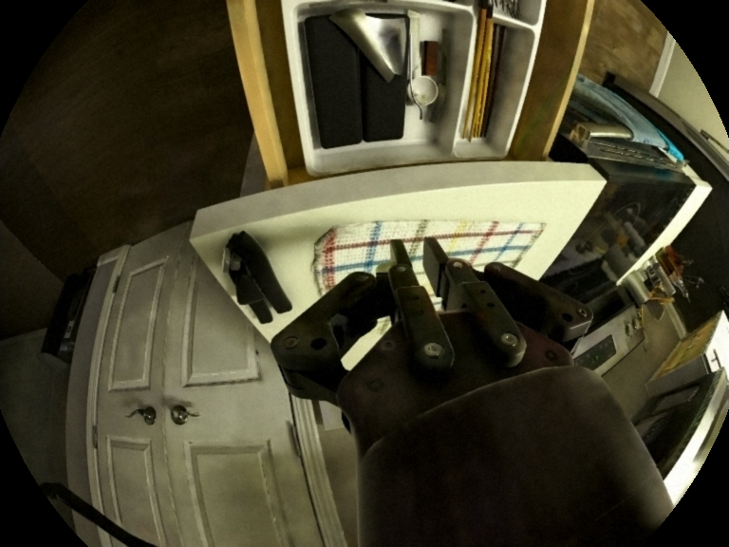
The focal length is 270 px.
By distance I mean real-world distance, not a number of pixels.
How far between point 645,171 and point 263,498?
1.180m

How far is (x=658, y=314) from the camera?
2.130 ft

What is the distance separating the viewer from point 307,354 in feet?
0.264

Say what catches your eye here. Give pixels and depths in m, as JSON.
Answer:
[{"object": "dark upright box", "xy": [85, 288], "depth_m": 0.957}, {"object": "door", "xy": [156, 264], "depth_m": 0.995}, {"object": "black rectangular slab", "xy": [387, 97], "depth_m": 0.257}, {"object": "black rectangular block", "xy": [336, 87], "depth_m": 0.234}, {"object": "can opener", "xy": [253, 254], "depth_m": 0.199}]

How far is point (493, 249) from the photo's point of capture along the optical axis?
11.81 inches

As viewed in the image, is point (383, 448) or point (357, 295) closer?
point (383, 448)

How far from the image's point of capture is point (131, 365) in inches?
28.12

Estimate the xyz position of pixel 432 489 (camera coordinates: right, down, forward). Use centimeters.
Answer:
(1.1, 3.4, 3.2)

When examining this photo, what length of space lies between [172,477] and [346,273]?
34.94 inches

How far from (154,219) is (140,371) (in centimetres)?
78.3

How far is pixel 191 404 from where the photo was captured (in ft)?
2.165

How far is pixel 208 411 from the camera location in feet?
2.153

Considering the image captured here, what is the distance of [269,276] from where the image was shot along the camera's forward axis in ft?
0.743

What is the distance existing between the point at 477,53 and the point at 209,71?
94.6cm

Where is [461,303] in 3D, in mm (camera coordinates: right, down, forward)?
(40, 12, 105)

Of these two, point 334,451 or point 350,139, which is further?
point 334,451

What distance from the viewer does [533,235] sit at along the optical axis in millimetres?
299

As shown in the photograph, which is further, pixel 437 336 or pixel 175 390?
pixel 175 390
